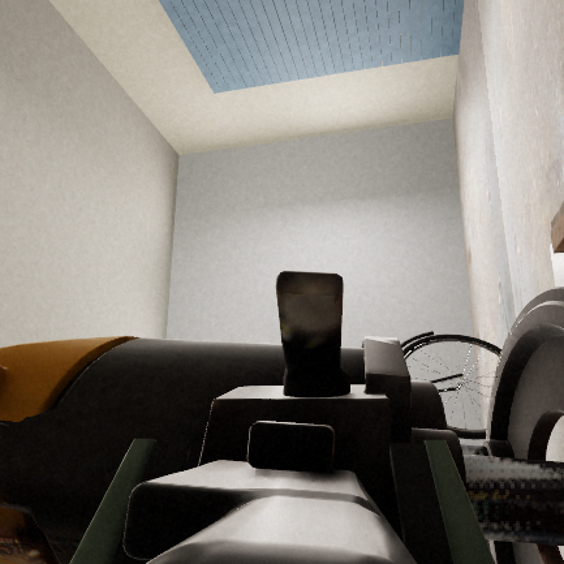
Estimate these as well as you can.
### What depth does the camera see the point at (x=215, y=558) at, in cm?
I'd estimate 3.3 centimetres.

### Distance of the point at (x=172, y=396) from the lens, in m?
It's about 0.162 metres away.

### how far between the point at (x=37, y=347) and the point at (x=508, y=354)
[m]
Close to 0.201 metres.

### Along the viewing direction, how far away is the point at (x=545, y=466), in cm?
The depth is 12.5 centimetres.

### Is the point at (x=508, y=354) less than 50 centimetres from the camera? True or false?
true

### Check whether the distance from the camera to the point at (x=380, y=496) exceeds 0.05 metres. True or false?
true

